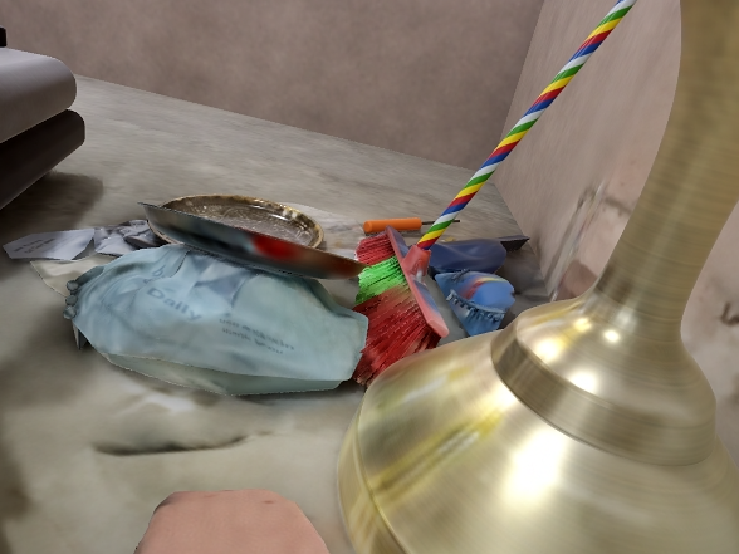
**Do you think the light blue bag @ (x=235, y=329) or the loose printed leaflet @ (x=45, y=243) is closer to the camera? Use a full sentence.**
In the depth comparison of the light blue bag @ (x=235, y=329) and the loose printed leaflet @ (x=45, y=243), the closer one is the light blue bag.

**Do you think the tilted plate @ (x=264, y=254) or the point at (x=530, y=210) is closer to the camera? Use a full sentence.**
In the depth comparison of the tilted plate @ (x=264, y=254) and the point at (x=530, y=210), the closer one is the tilted plate @ (x=264, y=254).

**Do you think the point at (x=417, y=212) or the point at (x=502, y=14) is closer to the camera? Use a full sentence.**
In the depth comparison of the point at (x=417, y=212) and the point at (x=502, y=14), the closer one is the point at (x=417, y=212).

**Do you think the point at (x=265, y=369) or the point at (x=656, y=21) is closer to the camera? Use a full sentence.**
In the depth comparison of the point at (x=265, y=369) and the point at (x=656, y=21), the closer one is the point at (x=265, y=369).

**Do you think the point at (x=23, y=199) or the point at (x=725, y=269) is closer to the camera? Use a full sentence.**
In the depth comparison of the point at (x=23, y=199) and the point at (x=725, y=269), the closer one is the point at (x=725, y=269).

